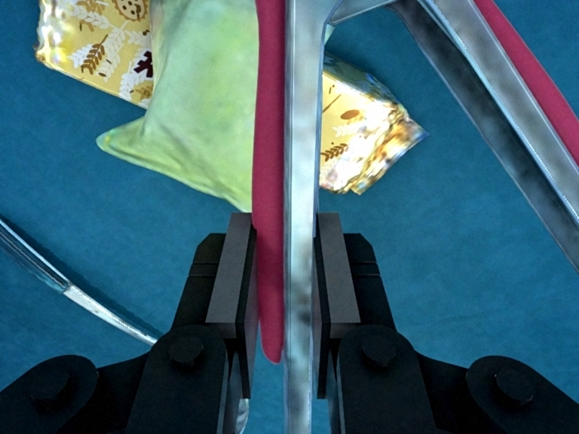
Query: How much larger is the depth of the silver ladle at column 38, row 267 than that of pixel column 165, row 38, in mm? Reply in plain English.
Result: I'd say 136 mm.
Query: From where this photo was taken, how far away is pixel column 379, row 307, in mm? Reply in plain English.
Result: Around 80 mm.
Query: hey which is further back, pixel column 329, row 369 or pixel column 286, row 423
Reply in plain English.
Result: Pixel column 286, row 423 is further.
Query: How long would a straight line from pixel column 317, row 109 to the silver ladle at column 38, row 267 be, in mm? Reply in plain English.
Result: 291 mm or so.
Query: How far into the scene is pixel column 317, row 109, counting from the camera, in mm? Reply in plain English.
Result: Roughly 83 mm.
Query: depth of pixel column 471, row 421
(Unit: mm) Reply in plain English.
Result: Approximately 60 mm.
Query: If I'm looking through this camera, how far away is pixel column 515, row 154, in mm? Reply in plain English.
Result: 104 mm from the camera.
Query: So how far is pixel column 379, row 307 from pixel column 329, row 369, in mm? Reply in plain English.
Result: approx 15 mm
